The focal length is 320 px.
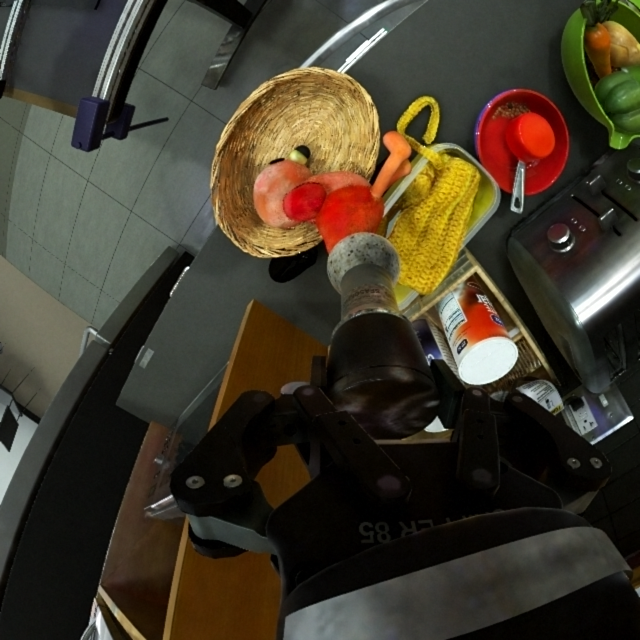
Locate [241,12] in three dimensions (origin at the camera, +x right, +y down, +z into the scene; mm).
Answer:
(-241, -945, 633)

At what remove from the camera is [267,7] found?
29.22 inches

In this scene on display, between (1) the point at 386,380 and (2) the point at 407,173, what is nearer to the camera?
(1) the point at 386,380

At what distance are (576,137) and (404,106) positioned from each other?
27.6cm

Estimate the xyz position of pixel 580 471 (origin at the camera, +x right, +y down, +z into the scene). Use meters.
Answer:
(0.081, 0.047, 0.068)

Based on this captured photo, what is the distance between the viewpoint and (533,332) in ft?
1.802

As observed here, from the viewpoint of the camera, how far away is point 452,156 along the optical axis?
321 millimetres

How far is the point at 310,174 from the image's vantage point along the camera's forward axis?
1.162 feet

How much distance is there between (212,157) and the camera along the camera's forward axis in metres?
1.134

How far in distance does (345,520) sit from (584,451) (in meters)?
0.085

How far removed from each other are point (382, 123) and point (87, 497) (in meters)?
0.997

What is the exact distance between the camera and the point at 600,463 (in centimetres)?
6.8

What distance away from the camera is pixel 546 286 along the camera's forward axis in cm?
32.0

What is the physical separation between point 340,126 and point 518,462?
0.384 m

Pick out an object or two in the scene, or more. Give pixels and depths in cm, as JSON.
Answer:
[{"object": "green colander bowl", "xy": [616, 141], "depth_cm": 24.0}, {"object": "red measuring cup", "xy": [526, 134], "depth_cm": 28.1}]

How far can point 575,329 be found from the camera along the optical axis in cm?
28.6

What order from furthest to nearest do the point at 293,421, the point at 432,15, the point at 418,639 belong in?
the point at 432,15
the point at 293,421
the point at 418,639

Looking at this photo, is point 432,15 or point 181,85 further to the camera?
point 181,85
